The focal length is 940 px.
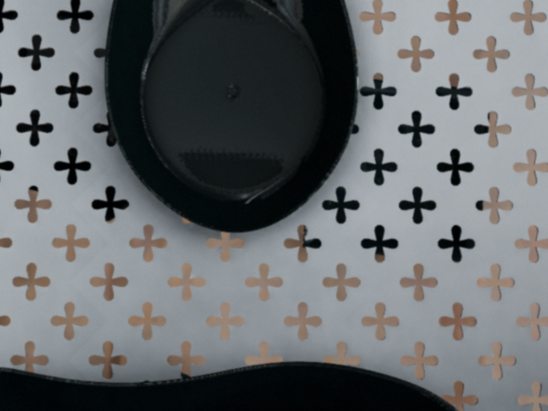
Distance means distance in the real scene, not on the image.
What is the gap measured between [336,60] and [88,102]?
5.2 cm

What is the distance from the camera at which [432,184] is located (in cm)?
19.6

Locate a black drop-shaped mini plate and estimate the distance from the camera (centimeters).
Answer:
(191, 107), 19.5 centimeters

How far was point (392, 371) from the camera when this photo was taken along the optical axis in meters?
0.19

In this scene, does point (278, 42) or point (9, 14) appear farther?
point (9, 14)

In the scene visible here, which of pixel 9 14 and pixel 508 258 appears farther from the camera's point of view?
pixel 9 14

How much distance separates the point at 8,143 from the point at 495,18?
0.346 ft

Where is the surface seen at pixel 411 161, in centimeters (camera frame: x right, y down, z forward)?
(2.9, -0.9, 19.6)

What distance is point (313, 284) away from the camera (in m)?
0.19

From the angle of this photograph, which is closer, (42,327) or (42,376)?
(42,376)

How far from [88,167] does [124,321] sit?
158 mm

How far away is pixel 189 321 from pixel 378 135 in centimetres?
5.5

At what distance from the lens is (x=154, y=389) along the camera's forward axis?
0.16 m

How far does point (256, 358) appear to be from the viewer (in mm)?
346

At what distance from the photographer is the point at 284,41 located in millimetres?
196

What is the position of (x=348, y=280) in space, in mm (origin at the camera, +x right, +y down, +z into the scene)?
(28, 28, 349)

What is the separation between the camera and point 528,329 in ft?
0.64

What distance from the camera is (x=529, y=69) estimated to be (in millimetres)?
198
